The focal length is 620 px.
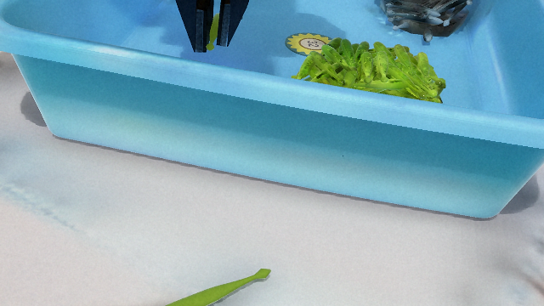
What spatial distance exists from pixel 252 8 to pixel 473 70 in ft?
0.469

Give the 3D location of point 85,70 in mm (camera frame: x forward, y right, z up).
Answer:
(227, -69, 30)

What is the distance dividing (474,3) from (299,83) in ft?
0.811

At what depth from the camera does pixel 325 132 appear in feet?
0.728

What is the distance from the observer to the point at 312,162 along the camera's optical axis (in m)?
0.236

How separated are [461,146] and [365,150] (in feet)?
0.110

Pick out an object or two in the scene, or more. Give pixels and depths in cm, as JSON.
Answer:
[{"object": "green soft lure", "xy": [226, 288], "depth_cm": 19.7}]

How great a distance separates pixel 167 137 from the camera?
0.800 ft

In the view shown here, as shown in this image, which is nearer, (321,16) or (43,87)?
(43,87)

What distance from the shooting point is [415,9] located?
385mm

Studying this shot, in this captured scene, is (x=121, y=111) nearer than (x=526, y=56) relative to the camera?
Yes

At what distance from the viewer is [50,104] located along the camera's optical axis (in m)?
0.246

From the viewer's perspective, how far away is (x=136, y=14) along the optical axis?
352mm

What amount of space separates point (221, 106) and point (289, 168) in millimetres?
38

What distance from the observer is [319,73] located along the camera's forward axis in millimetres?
284

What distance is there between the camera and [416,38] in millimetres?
383

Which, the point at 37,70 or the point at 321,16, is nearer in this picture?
the point at 37,70

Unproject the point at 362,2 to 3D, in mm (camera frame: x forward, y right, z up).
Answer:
(427, 63, 104)
